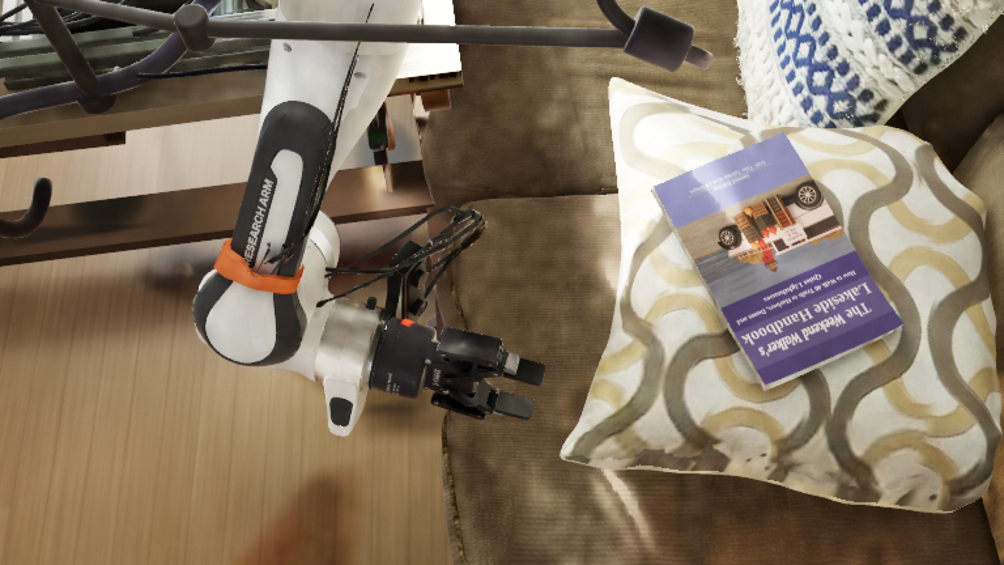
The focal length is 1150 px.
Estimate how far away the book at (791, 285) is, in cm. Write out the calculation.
Actual span ≈ 23.5 cm
Opposite edges: (717, 159), (835, 359)
Apparent span = √((835 - 717)² + (359 - 159)²) = 232 px
Depth = focal length · actual span / apparent span = 1150 · 23.5 / 232 = 116.5 cm
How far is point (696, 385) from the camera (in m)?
1.108
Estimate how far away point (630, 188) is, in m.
1.233
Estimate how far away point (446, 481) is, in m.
1.278
